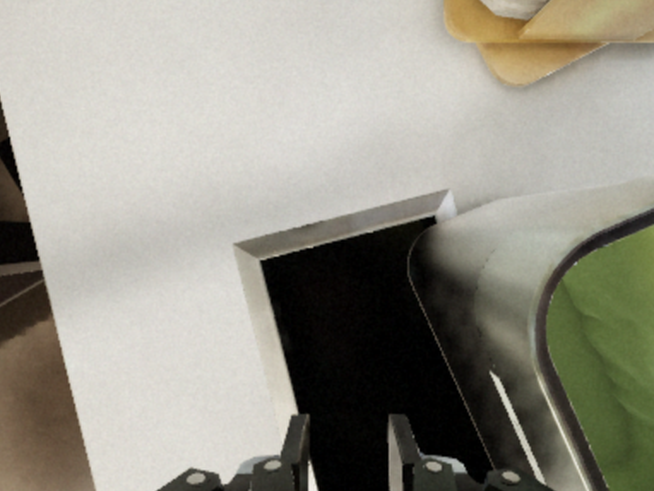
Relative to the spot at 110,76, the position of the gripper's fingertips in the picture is lower.
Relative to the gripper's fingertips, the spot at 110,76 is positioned 7.6 inches to the left, 8.2 inches up and 7.1 inches forward.
